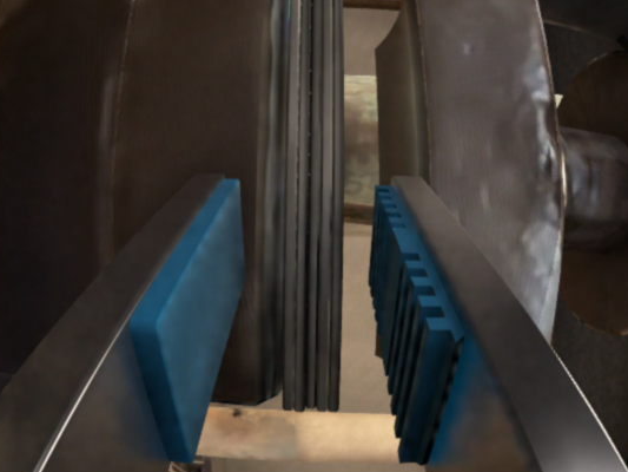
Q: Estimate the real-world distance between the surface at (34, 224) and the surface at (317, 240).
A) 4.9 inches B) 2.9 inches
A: B
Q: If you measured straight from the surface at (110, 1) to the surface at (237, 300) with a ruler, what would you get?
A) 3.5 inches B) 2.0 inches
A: A
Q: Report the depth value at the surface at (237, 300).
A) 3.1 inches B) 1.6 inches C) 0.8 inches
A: A
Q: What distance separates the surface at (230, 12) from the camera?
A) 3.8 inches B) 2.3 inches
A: A
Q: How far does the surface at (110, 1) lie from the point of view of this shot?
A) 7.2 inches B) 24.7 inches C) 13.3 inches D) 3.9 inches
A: D
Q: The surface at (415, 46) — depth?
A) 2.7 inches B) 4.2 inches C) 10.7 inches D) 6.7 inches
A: B
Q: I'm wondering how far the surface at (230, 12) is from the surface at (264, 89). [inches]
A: 0.9 inches
